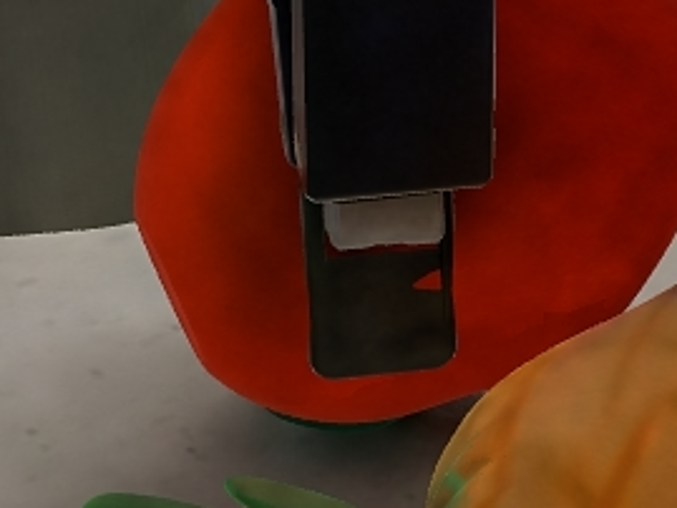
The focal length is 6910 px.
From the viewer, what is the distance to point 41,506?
3.410ft

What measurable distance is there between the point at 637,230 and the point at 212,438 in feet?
0.278

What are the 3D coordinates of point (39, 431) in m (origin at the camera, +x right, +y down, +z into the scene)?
(-0.046, 0.027, 1.057)

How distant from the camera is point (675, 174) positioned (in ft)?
3.302

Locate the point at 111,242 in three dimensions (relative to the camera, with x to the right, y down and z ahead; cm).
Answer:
(-3.6, -0.2, 110.3)

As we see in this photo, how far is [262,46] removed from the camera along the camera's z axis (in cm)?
100.3

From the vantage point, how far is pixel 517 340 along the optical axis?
39.87 inches

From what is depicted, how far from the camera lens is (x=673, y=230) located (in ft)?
3.321

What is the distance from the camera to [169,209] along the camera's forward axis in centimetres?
101.0

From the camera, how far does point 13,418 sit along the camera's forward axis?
3.478ft

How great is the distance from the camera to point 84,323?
1.083 meters

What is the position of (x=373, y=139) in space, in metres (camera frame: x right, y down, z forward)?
(0.005, -0.016, 0.957)

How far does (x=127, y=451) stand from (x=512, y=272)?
0.079 meters

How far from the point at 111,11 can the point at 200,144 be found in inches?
17.93

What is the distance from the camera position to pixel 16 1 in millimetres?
1471
